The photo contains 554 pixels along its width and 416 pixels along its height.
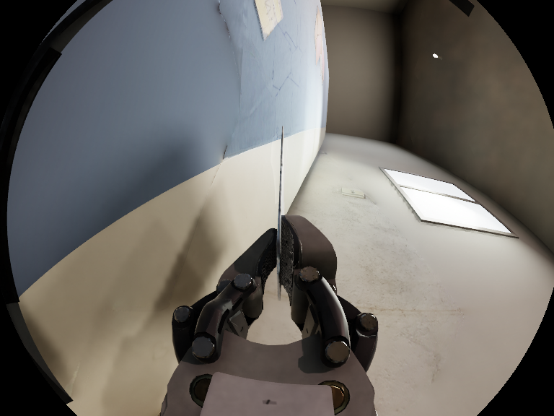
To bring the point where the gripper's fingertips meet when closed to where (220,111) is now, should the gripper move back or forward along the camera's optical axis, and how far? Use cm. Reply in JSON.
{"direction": "forward", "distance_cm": 5.6}

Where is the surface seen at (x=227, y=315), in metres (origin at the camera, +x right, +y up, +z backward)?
(-0.018, -0.039, -0.063)

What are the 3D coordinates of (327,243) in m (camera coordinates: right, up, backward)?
(0.022, -0.016, -0.084)

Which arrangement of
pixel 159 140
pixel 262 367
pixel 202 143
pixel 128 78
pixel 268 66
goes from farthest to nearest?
1. pixel 268 66
2. pixel 202 143
3. pixel 159 140
4. pixel 128 78
5. pixel 262 367

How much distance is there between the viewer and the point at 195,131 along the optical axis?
0.157 meters

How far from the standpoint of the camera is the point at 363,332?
6.5cm

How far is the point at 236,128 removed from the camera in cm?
23.0

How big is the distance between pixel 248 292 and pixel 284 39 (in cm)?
49.1

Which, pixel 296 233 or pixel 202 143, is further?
pixel 202 143

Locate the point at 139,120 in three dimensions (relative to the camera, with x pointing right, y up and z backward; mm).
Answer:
(-88, 56, -97)

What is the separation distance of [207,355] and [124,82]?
0.141 metres

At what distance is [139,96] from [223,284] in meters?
0.123

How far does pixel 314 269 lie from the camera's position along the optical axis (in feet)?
0.251

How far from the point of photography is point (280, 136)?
1.439 feet

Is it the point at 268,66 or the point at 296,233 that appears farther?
the point at 268,66

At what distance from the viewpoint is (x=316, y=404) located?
39 millimetres

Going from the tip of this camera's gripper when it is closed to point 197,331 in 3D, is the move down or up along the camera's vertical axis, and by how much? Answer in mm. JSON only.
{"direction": "down", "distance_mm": 26}

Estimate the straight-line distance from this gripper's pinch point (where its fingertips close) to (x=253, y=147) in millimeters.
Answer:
200

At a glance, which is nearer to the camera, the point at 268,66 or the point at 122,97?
the point at 122,97

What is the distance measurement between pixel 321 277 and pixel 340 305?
0.047 feet

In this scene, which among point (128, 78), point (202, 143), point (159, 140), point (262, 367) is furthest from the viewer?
point (202, 143)

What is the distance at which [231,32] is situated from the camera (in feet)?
0.522

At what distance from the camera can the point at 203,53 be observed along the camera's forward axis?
133 mm

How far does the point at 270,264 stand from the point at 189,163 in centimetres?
11.2

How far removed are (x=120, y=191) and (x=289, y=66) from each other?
19.34 inches

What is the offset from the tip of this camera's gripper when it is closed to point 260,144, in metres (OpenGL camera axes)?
(-0.029, 0.123, -0.192)

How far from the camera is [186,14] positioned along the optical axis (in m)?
0.093
